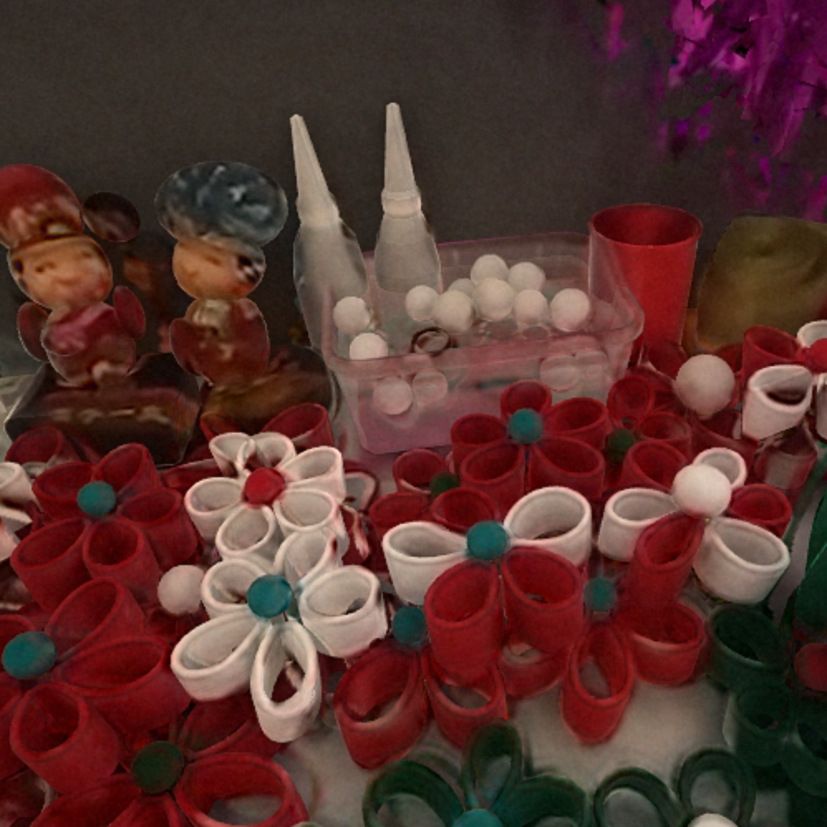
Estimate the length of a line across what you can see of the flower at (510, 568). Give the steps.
Actual size ≈ 4.7 cm
Edges: (397, 594), (591, 550)
Apparent size = √((591 - 397)² + (594 - 550)²) = 199 px
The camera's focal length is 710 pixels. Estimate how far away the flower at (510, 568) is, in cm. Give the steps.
Depth = focal length · actual size / apparent size = 710 · 4.7 / 199 = 16.8 cm
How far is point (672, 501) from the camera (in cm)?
17.1
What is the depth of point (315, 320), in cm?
26.2
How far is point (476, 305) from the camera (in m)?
0.238
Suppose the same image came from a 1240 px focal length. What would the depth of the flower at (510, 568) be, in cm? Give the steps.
Depth = focal length · actual size / apparent size = 1240 · 4.7 / 199 = 29.3 cm
